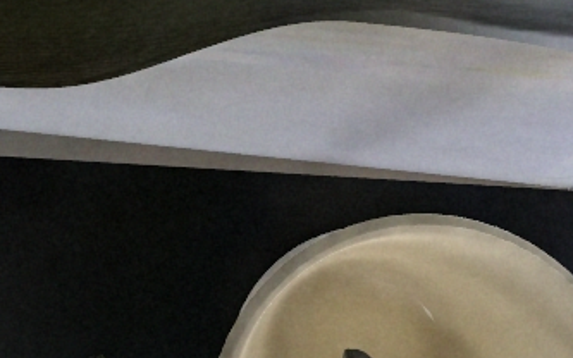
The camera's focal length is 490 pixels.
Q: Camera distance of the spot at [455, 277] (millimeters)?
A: 141 mm
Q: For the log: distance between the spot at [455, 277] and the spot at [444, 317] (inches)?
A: 0.9 in
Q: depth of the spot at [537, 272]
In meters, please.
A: 0.108 m
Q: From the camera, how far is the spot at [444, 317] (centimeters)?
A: 15.8 cm
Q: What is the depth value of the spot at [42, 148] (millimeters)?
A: 855 mm
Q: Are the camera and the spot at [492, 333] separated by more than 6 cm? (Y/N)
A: Y
